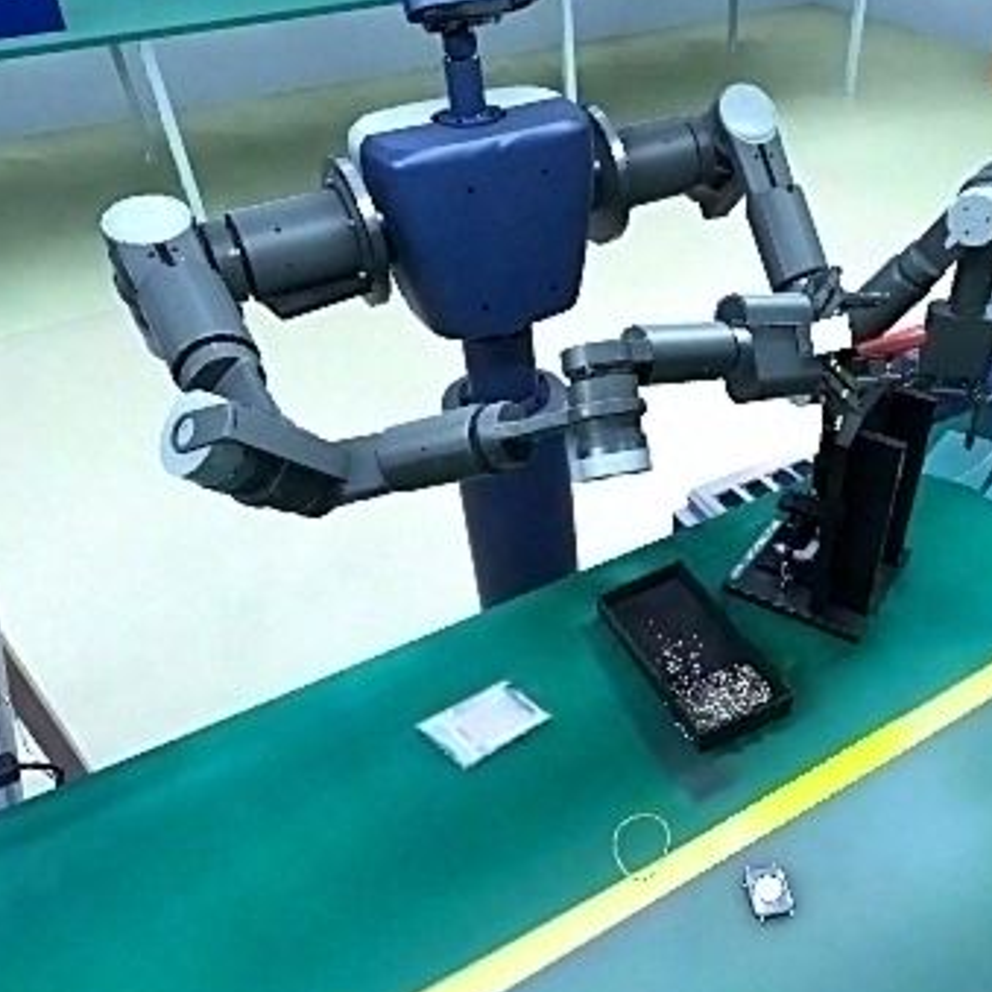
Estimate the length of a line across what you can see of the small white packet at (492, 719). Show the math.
Physical span: about 10.7 cm
Endpoints: (440, 745), (532, 700)
Span in the image = sqrt((532 - 440)^2 + (745 - 700)^2) = 102 px
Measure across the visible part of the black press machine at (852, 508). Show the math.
Physical span: about 28.9 cm
Endpoints: (788, 617), (921, 392)
Span in the image = sqrt((921 - 788)^2 + (617 - 392)^2) = 261 px
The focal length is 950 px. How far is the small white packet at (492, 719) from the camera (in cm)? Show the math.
Depth = focal length * physical span / span in the image = 950 * 10.7 / 102 = 99.7 cm
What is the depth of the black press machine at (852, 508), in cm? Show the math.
Depth = focal length * physical span / span in the image = 950 * 28.9 / 261 = 105.2 cm
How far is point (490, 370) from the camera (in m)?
1.316
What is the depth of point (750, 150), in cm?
128.1
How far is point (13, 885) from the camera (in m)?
0.872
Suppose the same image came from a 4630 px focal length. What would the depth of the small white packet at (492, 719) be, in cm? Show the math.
Depth = focal length * physical span / span in the image = 4630 * 10.7 / 102 = 485.7 cm
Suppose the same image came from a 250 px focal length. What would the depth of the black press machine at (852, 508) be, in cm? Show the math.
Depth = focal length * physical span / span in the image = 250 * 28.9 / 261 = 27.7 cm
